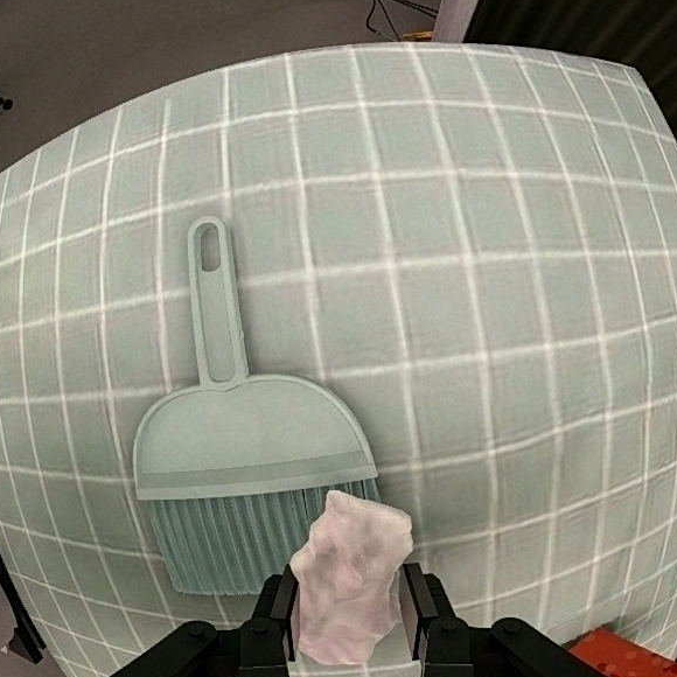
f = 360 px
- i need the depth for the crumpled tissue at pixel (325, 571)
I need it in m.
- 0.106 m
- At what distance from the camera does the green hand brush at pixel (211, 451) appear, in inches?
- 6.1 in
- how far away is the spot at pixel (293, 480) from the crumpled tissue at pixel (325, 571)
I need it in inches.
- 1.9 in
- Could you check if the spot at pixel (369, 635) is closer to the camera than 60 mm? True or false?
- false
